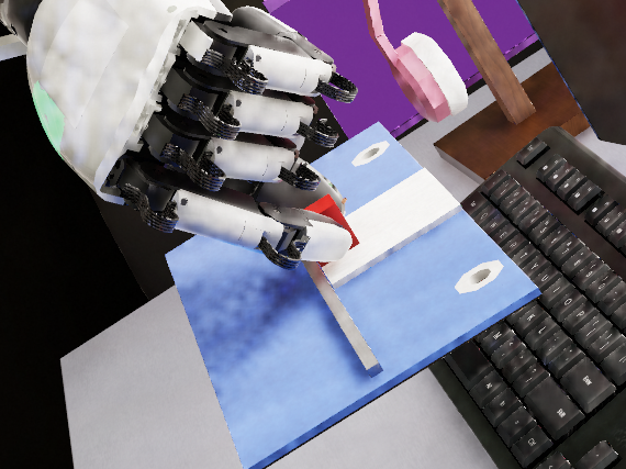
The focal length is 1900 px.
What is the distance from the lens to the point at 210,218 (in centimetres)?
76.0

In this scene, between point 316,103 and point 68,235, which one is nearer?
point 316,103

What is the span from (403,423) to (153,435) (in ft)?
0.72

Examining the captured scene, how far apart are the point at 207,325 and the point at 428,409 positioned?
20.1cm

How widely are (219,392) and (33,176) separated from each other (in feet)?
3.60

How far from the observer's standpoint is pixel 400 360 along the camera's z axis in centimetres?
70.9

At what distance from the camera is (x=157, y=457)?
1.14 m

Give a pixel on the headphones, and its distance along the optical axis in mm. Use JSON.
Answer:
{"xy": [442, 85], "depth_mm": 1141}

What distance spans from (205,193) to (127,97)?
52mm

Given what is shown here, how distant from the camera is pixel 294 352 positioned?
76.8cm

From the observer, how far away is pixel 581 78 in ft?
3.12

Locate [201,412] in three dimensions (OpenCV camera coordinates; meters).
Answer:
(-0.068, 0.109, 1.159)

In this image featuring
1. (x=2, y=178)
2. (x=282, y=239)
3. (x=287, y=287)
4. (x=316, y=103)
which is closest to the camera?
(x=282, y=239)

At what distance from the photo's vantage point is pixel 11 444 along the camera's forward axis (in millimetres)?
1921

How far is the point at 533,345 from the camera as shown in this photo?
94.7cm

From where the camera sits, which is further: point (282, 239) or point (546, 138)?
point (546, 138)

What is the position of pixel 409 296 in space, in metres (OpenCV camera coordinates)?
(0.038, 0.025, 0.756)

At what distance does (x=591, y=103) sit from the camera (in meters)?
0.96
